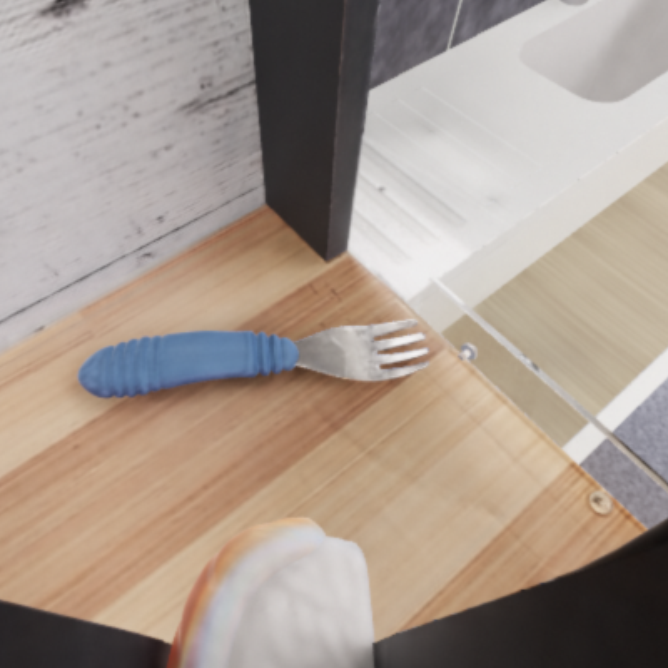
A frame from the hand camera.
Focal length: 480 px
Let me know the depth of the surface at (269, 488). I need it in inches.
about 6.5 in
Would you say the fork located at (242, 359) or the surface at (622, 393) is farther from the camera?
the surface at (622, 393)
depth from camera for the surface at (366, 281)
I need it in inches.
about 8.4 in
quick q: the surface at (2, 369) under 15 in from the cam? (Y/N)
Y
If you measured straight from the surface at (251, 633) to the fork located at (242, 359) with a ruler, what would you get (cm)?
about 11.6 cm
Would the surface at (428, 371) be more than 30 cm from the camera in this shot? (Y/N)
N
